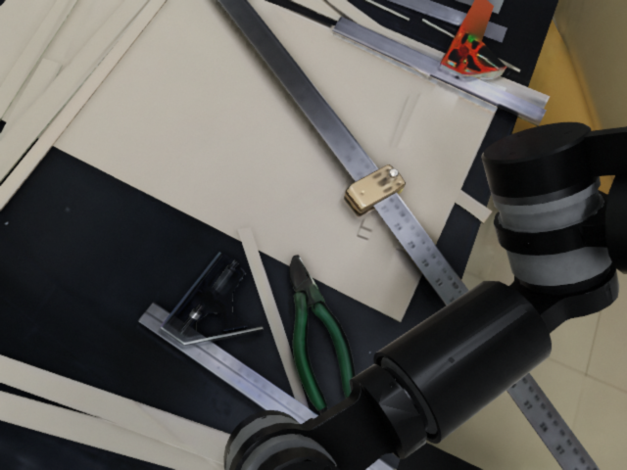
What is the depth value of the red-headed combination square at pixel (462,58)?
[A] 62.6 centimetres
[B] 136.7 centimetres
[C] 28.7 centimetres
[D] 298.3 centimetres
A

From the camera, how far is the green handled pliers at pixel (306,288)?
[A] 52.1 centimetres
[B] 12.1 centimetres
[C] 108.3 centimetres
[D] 25.1 centimetres
A

What's the as-the-crow-flies distance from the red-headed combination square at pixel (462,58) to the long cream strip at pixel (128,410)?
[A] 58.1 centimetres
[B] 92.4 centimetres
A

